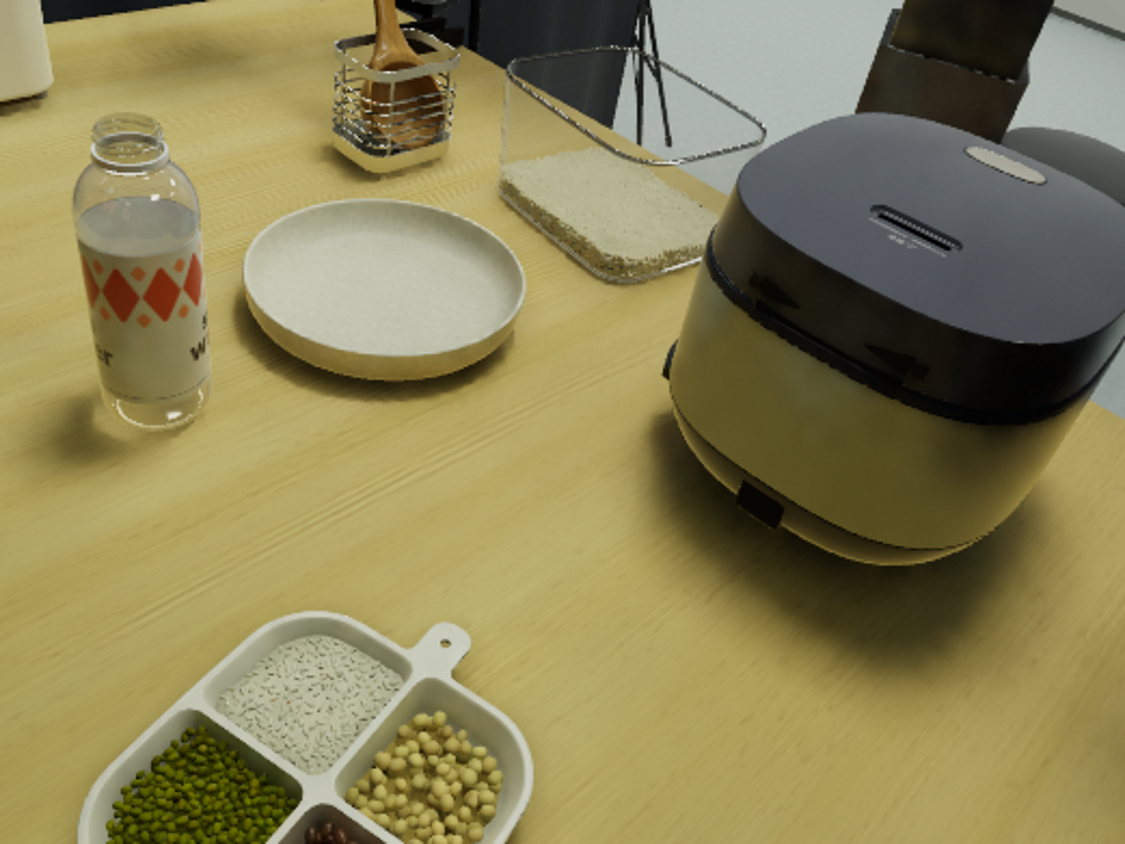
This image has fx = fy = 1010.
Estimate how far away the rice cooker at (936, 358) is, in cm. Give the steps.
True size: about 22.3 cm
Edges: (702, 256), (1074, 419)
Size in the image = sqrt((1074 - 702)^2 + (419 - 256)^2) = 406 px
Depth = focal length * true size / size in the image = 1010 * 22.3 / 406 = 55.5 cm
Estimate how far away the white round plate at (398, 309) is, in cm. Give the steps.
True size: about 20.9 cm
Edges: (244, 289), (526, 289)
Size in the image = 526 - 244 = 282 px
Depth = focal length * true size / size in the image = 1010 * 20.9 / 282 = 74.9 cm
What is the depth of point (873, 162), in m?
0.626
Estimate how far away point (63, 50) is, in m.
1.026
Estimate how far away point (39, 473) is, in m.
0.593
